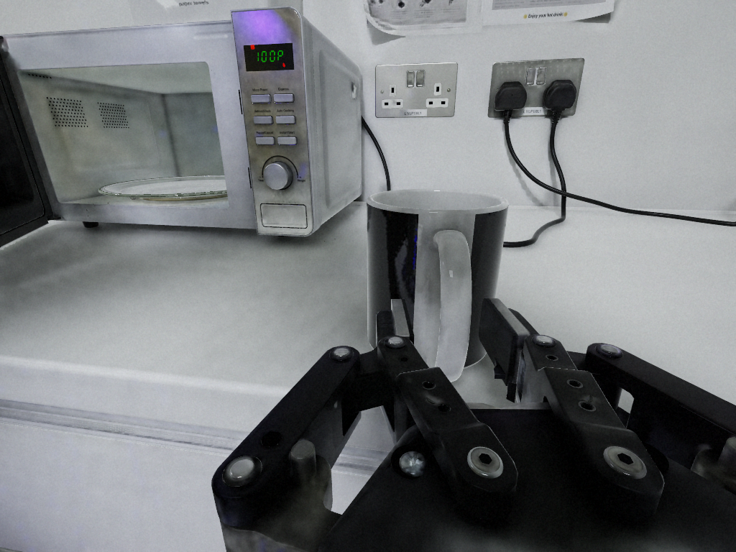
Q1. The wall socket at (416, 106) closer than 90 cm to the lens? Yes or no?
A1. yes

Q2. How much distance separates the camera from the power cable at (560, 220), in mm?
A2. ~557 mm

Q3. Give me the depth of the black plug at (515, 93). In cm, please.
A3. ~59.6 cm

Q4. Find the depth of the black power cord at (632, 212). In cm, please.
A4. ~60.8 cm

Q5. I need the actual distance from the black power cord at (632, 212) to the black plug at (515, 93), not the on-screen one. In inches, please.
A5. ~11.3 in

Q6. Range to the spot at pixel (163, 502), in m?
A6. ~0.253 m

